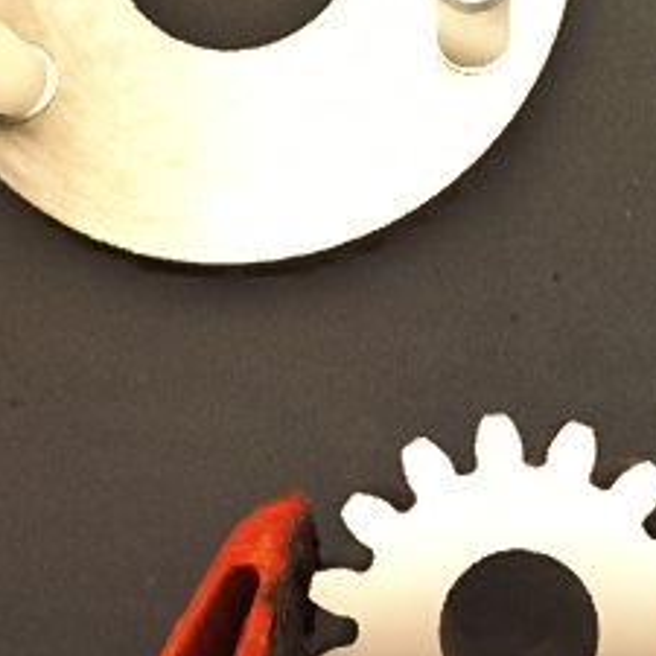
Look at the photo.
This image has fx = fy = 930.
How far is the point at (x=637, y=520) from where the picture was taken? Tell me briefly.
Answer: Roughly 8.9 centimeters.
In this picture, how far from the camera is the point at (x=310, y=150)? Tell me briefly.
Answer: Somewhere near 18.5 centimeters.
How much distance separates the camera from the point at (x=561, y=132)? Tell me briefly.
Answer: Around 18.5 centimeters.
Is the gap between the camera and the point at (x=196, y=295) smaller than 9.2 centimeters? Write 1 for yes and 0 for no.
Answer: 0
Depth to the point at (x=430, y=325), please. Tell me briefly.
Answer: It's roughly 18.5 centimeters from the lens.
How far away from the viewer does the point at (x=613, y=24) sit? Tell me briefly.
Answer: About 18.5 centimeters from the camera.
Give me the depth of the point at (x=106, y=631). Tell me briefly.
Answer: Estimated at 19.0 centimeters.
